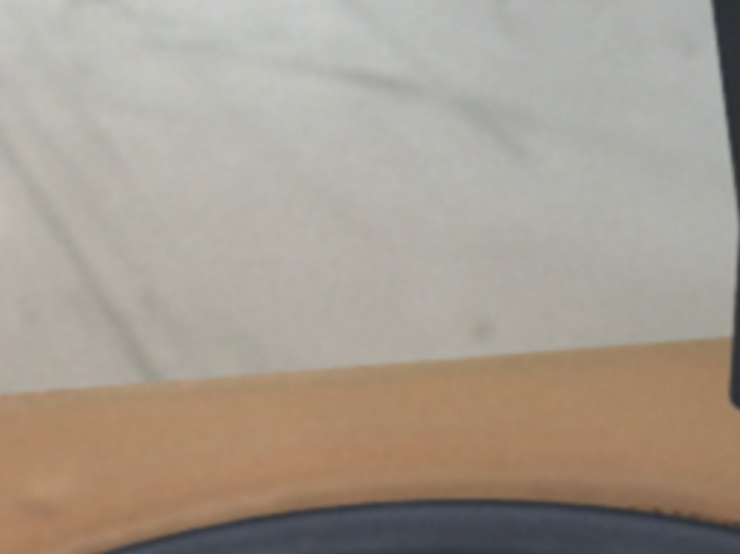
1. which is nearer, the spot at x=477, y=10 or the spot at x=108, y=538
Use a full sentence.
Between the spot at x=108, y=538 and the spot at x=477, y=10, the nearer to the camera turns out to be the spot at x=108, y=538.
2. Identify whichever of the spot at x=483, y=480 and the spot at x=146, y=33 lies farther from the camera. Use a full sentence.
Of the spot at x=483, y=480 and the spot at x=146, y=33, the one farther from the camera is the spot at x=146, y=33.
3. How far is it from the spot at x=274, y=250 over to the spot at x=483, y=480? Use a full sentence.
The straight-line distance between the spot at x=274, y=250 and the spot at x=483, y=480 is 21.7 cm.
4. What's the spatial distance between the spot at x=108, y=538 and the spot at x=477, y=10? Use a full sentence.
In the real scene, the spot at x=108, y=538 and the spot at x=477, y=10 are separated by 26.1 cm, point to point.
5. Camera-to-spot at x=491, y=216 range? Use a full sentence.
From the viewpoint of this photo, the spot at x=491, y=216 is 76.0 cm away.
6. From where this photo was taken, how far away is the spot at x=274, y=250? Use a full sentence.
The estimated depth of the spot at x=274, y=250 from the camera is 76.3 cm.
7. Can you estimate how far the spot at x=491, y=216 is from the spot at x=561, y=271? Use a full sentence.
The segment joining the spot at x=561, y=271 and the spot at x=491, y=216 has a length of 2.2 cm.
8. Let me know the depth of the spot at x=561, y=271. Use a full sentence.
The spot at x=561, y=271 lies at roughly 75.3 cm from the camera.
